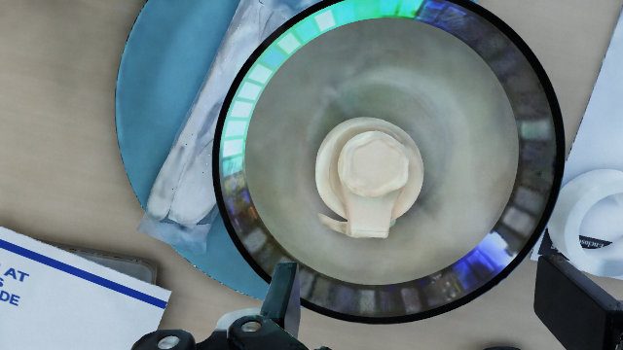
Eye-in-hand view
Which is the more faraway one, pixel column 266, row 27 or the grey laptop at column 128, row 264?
grey laptop at column 128, row 264
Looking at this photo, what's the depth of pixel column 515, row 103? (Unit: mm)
262
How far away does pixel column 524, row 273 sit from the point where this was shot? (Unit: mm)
348
